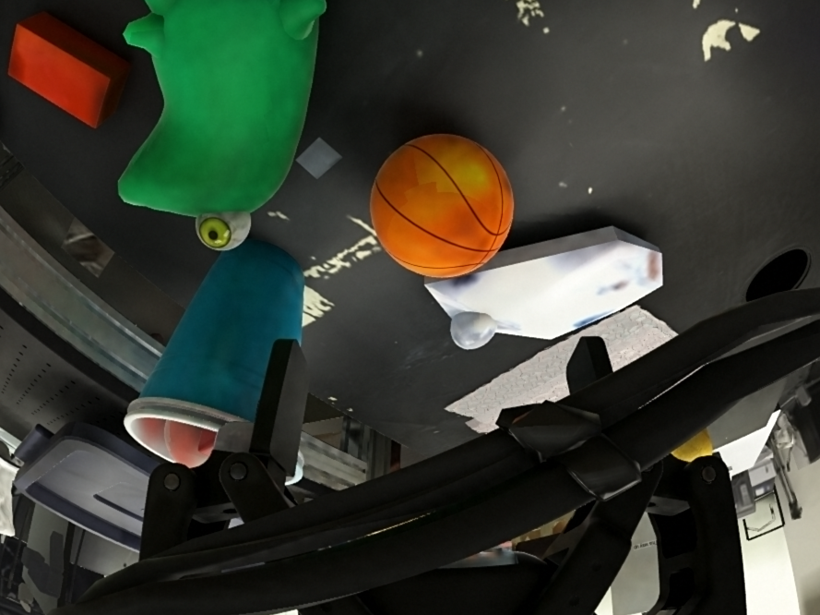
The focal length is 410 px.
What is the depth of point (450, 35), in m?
0.156
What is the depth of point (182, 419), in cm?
13.5
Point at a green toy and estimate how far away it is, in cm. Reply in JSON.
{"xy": [207, 161], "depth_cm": 13.1}
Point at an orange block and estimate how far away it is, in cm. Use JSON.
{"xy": [39, 41], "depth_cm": 11.5}
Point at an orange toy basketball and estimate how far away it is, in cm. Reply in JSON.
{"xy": [415, 218], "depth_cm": 15.2}
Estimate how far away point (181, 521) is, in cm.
7.3
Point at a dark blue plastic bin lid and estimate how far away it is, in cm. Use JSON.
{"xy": [74, 489], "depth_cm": 27.4}
